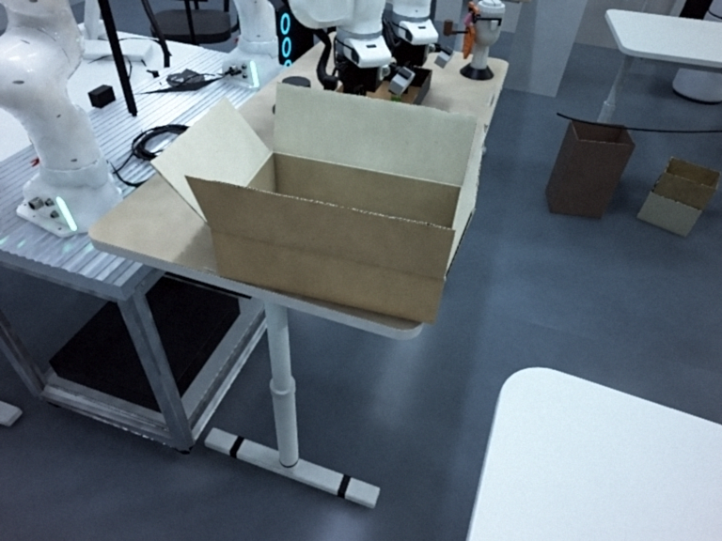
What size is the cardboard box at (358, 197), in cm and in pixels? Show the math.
Actual size ≈ 45.3 cm
Edge pixels: (160, 153), (469, 223)
Size in the image = √((469 - 160)² + (223 - 153)²) = 317 px
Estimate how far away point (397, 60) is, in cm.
122.6
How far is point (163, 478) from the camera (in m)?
1.456
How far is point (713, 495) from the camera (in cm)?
62.8
